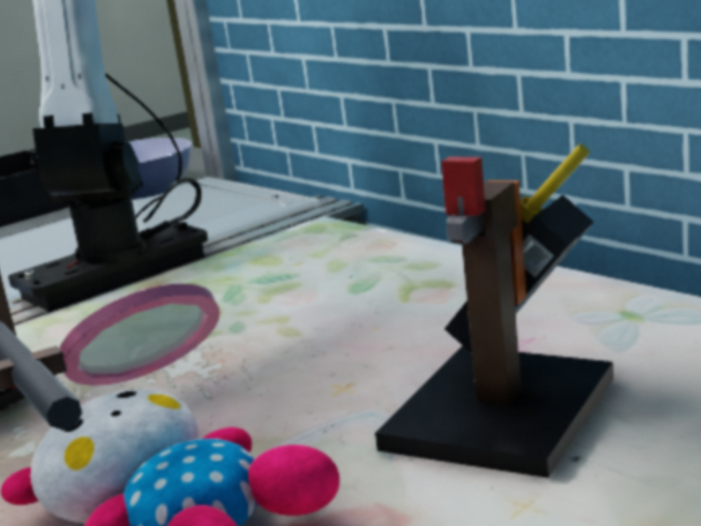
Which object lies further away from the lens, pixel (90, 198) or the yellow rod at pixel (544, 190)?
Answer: pixel (90, 198)
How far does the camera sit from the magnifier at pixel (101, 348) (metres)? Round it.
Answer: 0.59 m
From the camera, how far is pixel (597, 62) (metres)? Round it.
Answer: 0.94 m
